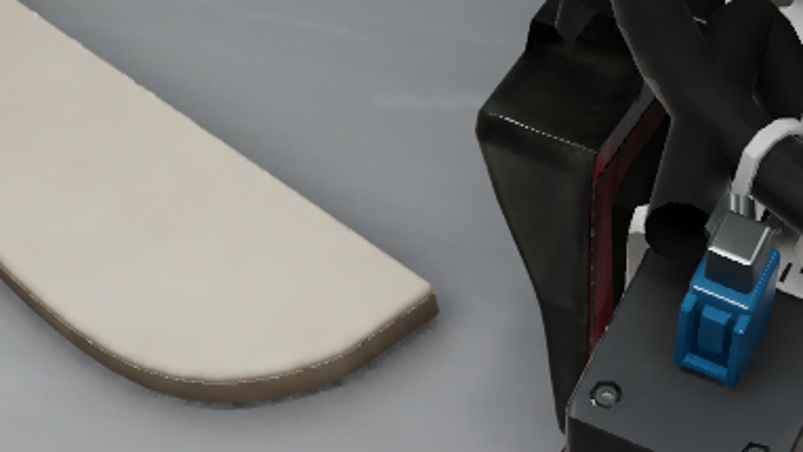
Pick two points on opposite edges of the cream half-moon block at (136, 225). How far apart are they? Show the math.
True size: about 4.2 cm
Edges: (61, 336), (204, 128)
Apparent size = sqrt((204 - 61)^2 + (336 - 128)^2) = 252 px
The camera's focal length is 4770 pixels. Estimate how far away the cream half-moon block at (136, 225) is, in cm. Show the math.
Distance from the camera = focal length * true size / apparent size = 4770 * 4.2 / 252 = 79.5 cm
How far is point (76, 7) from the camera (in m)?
0.818
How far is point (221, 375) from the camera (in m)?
0.780
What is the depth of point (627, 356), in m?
0.622
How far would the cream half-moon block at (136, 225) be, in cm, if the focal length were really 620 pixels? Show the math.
Distance from the camera = focal length * true size / apparent size = 620 * 4.2 / 252 = 10.3 cm
